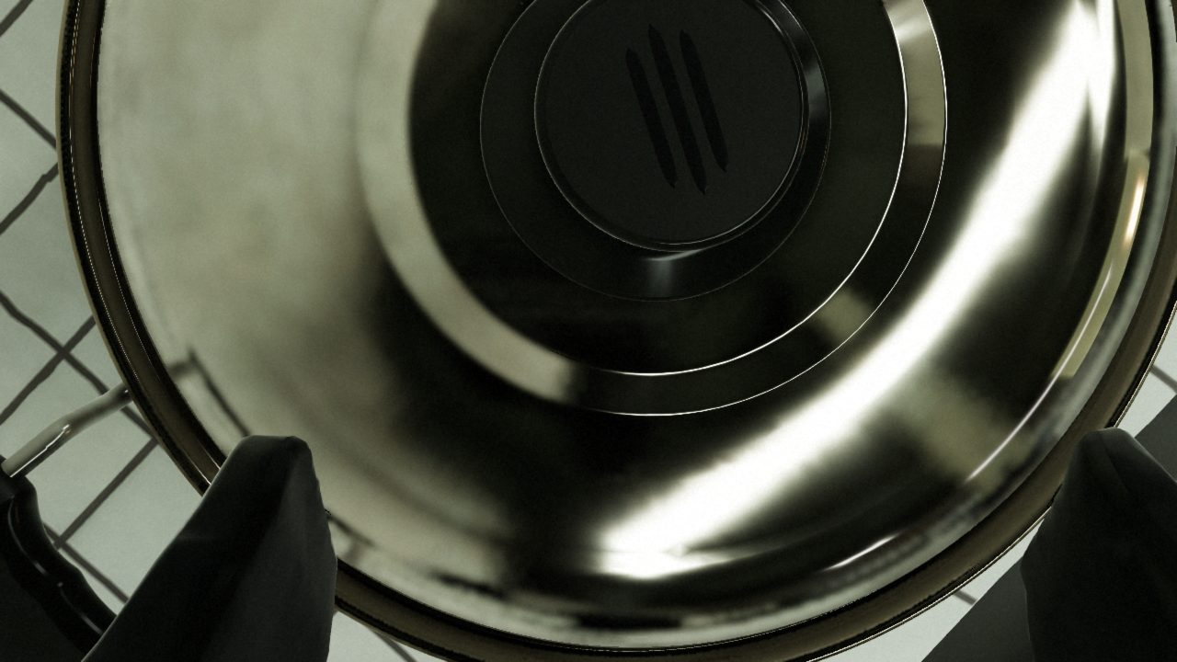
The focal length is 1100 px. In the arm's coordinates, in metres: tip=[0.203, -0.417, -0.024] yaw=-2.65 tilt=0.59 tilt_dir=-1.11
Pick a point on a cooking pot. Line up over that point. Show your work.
Cooking pot: pixel (40, 597)
Where the gripper would land: (636, 373)
Offset right in the picture: about -0.107 m
Offset up in the picture: about -0.043 m
Picture right, in the arm's axes = (cos(yaw), sin(yaw)) = (cos(-2.65), sin(-2.65)) = (-0.882, -0.472)
Picture up, in the arm's axes = (-sin(yaw), cos(yaw)) = (0.472, -0.882)
Move = offset right * picture right + offset up * picture up = -0.107 * (-0.882, -0.472) + (-0.043) * (0.472, -0.882) = (0.074, 0.088) m
New position = tip + move = (0.203, -0.417) + (0.074, 0.088) = (0.277, -0.329) m
Distance to move = sqrt(0.074^2 + 0.088^2) = 0.115 m
Lined up already (within 0.02 m)? 0.115 >= 0.02, so no
